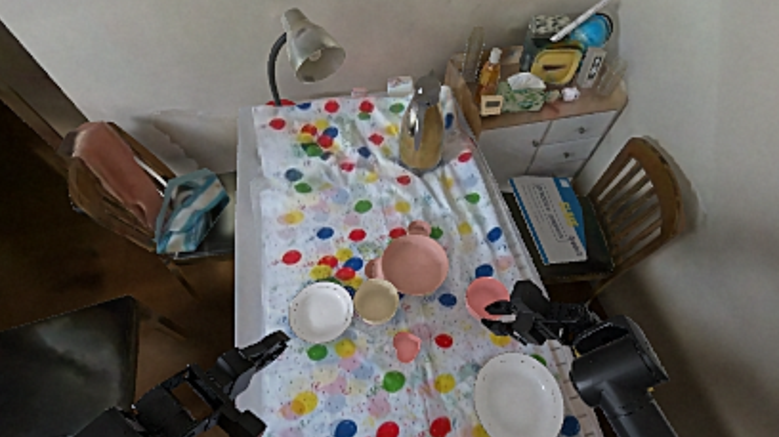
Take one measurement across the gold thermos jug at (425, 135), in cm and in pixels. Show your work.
Real span ≈ 13.1 cm
Opposite edges: (401, 130), (444, 139)
Span in pixels = √((444 - 401)² + (139 - 130)²) = 44 px
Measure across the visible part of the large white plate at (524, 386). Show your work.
Real span ≈ 19.8 cm
Opposite edges: (487, 434), (549, 372)
Span in pixels = √((549 - 487)² + (434 - 372)²) = 88 px
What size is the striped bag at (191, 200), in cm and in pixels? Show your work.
Real span ≈ 32.4 cm
Opposite edges: (156, 250), (212, 171)
Span in pixels = √((212 - 156)² + (250 - 171)²) = 97 px
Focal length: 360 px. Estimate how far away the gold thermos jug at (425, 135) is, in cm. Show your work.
Depth = focal length · real span / span in pixels = 360 · 13.1 / 44 = 107.2 cm
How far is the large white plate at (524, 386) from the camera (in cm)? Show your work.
Depth = focal length · real span / span in pixels = 360 · 19.8 / 88 = 81.0 cm
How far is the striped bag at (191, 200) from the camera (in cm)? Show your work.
Depth = focal length · real span / span in pixels = 360 · 32.4 / 97 = 120.2 cm
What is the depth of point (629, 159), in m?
1.349
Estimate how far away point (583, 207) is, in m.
1.506
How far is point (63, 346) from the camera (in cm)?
107.6
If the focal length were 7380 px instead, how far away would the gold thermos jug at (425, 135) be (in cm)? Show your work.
Depth = focal length · real span / span in pixels = 7380 · 13.1 / 44 = 2197.2 cm
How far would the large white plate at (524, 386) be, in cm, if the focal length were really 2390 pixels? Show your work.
Depth = focal length · real span / span in pixels = 2390 · 19.8 / 88 = 537.8 cm
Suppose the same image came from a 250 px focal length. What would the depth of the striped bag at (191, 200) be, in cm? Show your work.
Depth = focal length · real span / span in pixels = 250 · 32.4 / 97 = 83.5 cm
